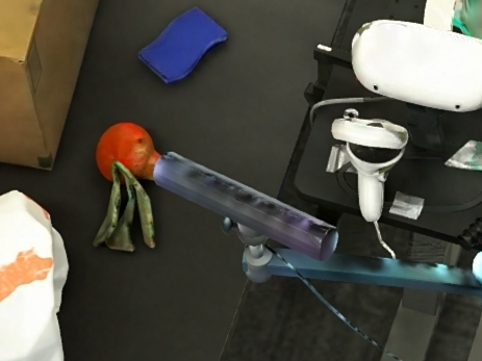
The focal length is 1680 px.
The camera is separated from the white vr headset at (399,72) by 1.93 m.
The object referred to as the blue sponge is roughly 0.12 m long.
